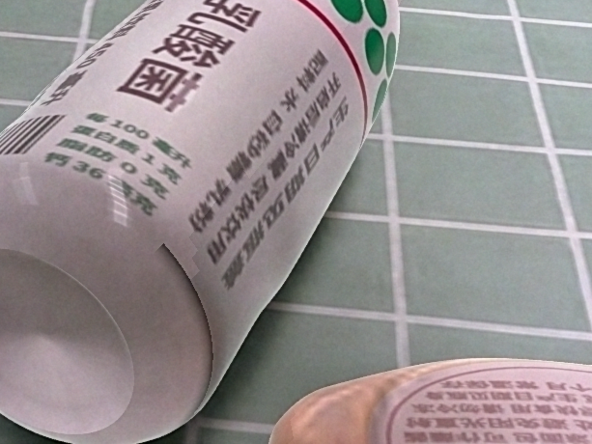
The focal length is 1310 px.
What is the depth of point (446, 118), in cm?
39.3
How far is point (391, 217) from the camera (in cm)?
35.1
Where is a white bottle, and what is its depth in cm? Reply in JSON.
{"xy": [285, 46], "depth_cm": 29.9}
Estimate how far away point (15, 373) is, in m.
0.263
